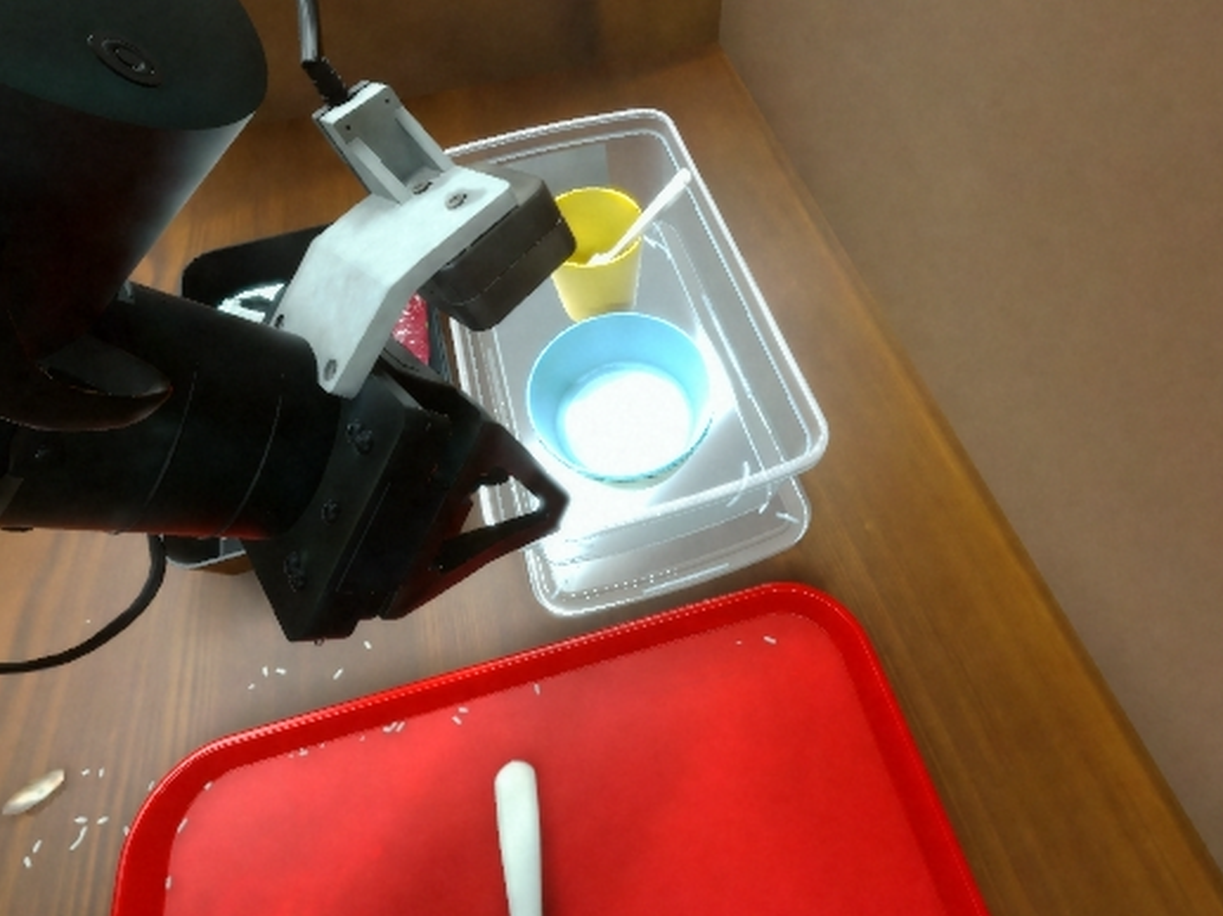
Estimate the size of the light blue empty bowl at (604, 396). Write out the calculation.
Real size ≈ 12.1 cm
Opposite edges: (527, 396), (716, 396)
Apparent size = 716 - 527 = 189 px
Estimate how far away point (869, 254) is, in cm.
50.0
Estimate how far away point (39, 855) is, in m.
0.327
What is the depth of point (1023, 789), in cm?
33.5
